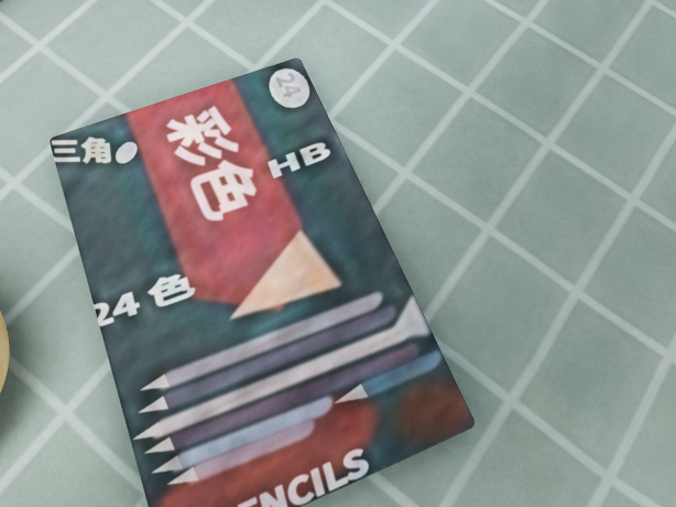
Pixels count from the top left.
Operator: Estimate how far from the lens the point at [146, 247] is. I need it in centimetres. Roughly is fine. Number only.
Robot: 12
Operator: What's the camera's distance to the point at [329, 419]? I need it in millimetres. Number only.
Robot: 118
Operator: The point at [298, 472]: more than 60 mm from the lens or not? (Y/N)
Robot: Y.
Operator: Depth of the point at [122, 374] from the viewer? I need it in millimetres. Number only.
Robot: 111
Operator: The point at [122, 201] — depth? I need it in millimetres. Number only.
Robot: 127
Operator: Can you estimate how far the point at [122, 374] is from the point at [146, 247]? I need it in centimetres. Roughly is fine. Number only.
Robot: 4
